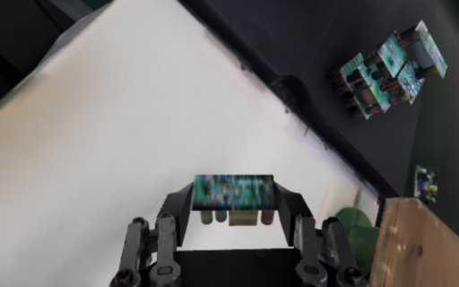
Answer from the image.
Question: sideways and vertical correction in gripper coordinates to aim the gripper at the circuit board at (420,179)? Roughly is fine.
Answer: It's 31 centimetres right and 9 centimetres down in the gripper's frame.

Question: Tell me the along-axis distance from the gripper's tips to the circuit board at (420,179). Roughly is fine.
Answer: The circuit board at (420,179): 21 centimetres.

